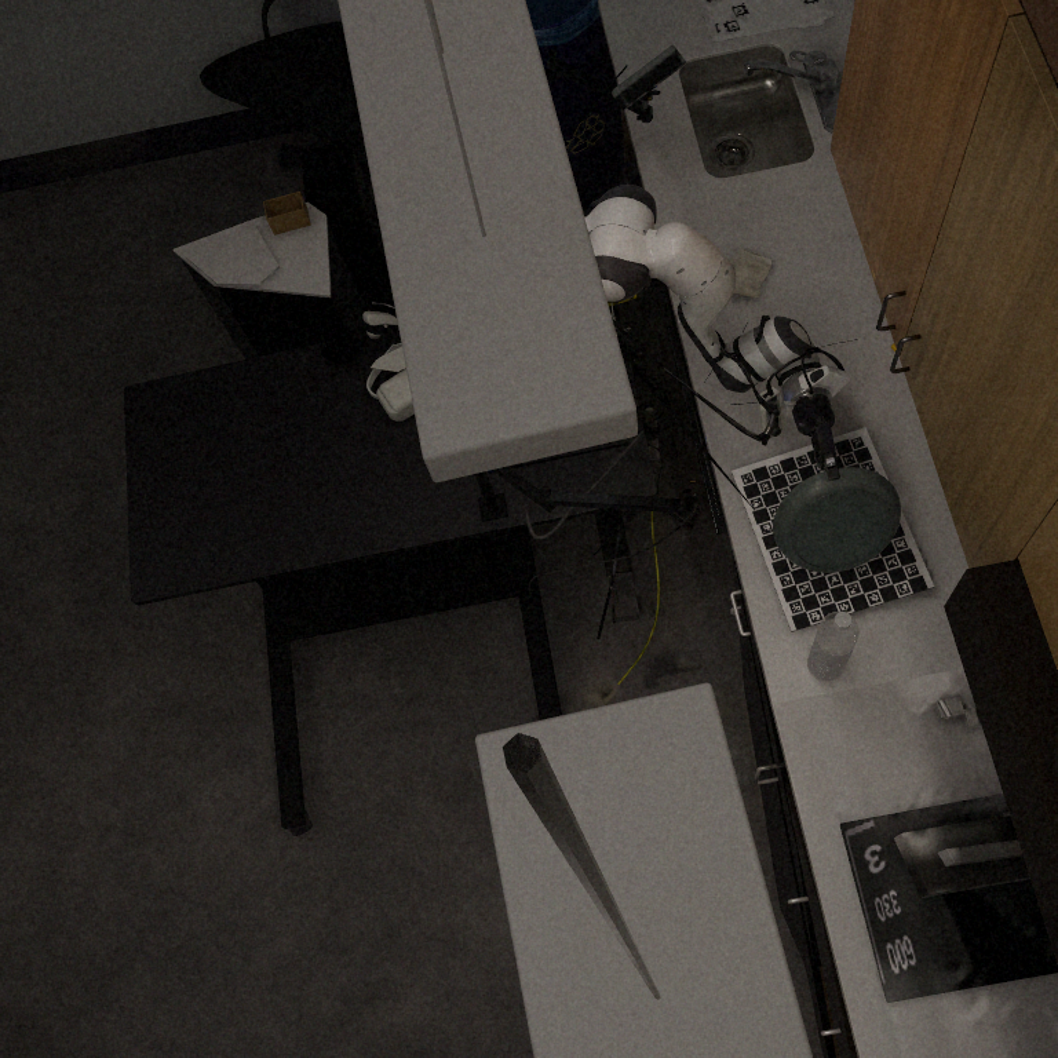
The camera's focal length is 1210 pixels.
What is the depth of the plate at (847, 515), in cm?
226.3
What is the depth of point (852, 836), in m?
2.259
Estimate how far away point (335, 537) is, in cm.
271.6
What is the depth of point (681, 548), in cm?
344.6
